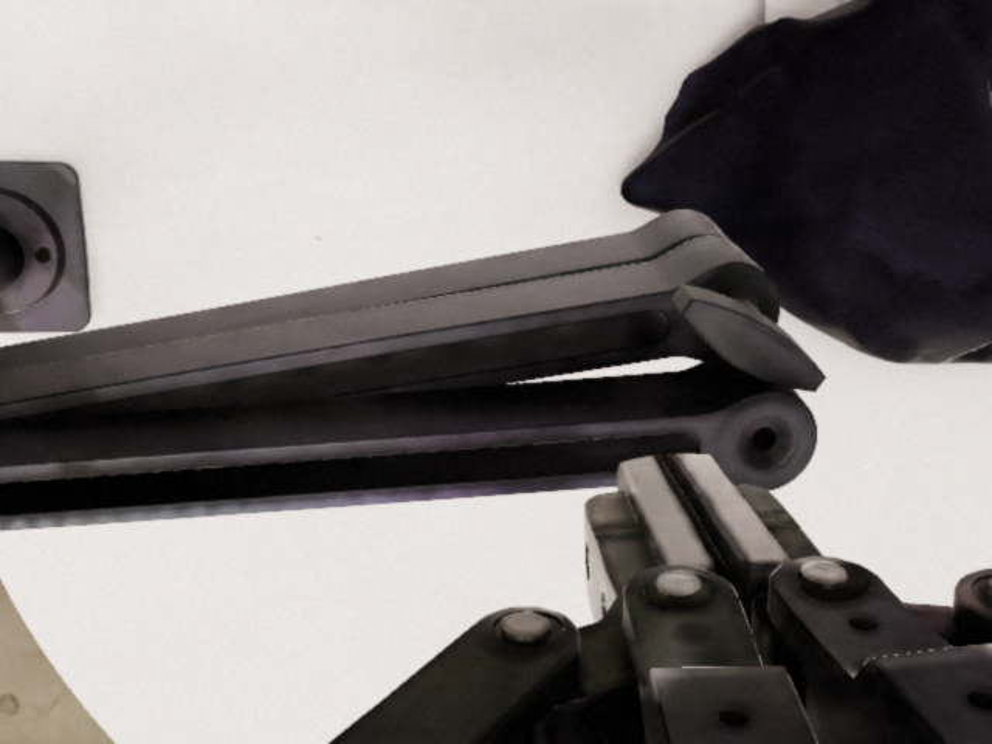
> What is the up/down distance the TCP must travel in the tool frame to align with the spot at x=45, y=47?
0.061 m up
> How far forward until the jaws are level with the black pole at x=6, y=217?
0.310 m
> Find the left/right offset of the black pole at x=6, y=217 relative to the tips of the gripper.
0.204 m to the left
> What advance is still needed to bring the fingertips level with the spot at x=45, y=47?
0.316 m
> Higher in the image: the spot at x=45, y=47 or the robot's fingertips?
the spot at x=45, y=47
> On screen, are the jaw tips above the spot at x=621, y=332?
no
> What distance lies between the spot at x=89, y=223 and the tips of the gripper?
0.367 m
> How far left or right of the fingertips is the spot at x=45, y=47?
0.183 m to the left
